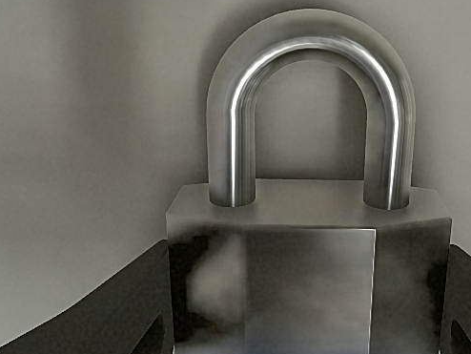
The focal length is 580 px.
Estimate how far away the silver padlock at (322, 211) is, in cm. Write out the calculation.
Real size ≈ 5.2 cm
Edges: (167, 211), (449, 211)
Apparent size = 449 - 167 = 282 px
Depth = focal length · real size / apparent size = 580 · 5.2 / 282 = 10.7 cm
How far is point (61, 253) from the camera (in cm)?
13.6
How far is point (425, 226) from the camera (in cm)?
10.4
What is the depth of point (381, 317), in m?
0.107
